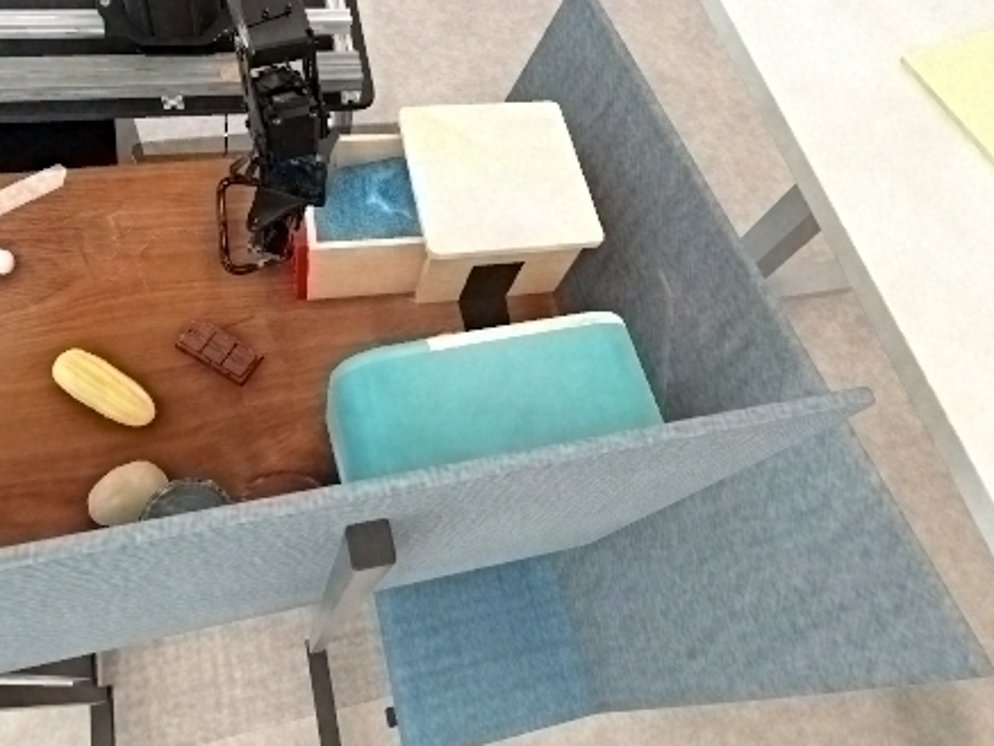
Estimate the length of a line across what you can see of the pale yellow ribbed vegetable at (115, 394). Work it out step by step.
True size: about 8.6 cm
Edges: (57, 359), (154, 418)
Size in pixels = sqrt((154 - 57)^2 + (418 - 359)^2) = 114 px
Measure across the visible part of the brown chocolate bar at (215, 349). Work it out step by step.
True size: about 6.6 cm
Edges: (186, 332), (254, 372)
Size in pixels = sqrt((254 - 186)^2 + (372 - 332)^2) = 79 px
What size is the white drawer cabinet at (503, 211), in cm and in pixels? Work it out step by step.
True size: about 17.0 cm
Edges: (493, 105), (512, 295)
Size in pixels = sqrt((512 - 493)^2 + (295 - 105)^2) = 191 px
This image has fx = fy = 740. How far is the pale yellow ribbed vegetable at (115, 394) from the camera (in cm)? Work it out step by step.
Depth = focal length * true size / size in pixels = 740 * 8.6 / 114 = 55.8 cm
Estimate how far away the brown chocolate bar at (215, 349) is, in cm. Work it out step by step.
Depth = focal length * true size / size in pixels = 740 * 6.6 / 79 = 61.8 cm
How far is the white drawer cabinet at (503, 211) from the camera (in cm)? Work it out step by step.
Depth = focal length * true size / size in pixels = 740 * 17.0 / 191 = 65.9 cm
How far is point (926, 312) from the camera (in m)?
0.688
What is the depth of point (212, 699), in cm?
109.0
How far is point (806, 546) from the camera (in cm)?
53.9
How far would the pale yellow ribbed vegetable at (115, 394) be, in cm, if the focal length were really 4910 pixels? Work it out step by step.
Depth = focal length * true size / size in pixels = 4910 * 8.6 / 114 = 370.4 cm
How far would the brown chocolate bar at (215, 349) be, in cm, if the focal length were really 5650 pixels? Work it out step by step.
Depth = focal length * true size / size in pixels = 5650 * 6.6 / 79 = 472.0 cm
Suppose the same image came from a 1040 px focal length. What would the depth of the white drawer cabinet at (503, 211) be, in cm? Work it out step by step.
Depth = focal length * true size / size in pixels = 1040 * 17.0 / 191 = 92.6 cm
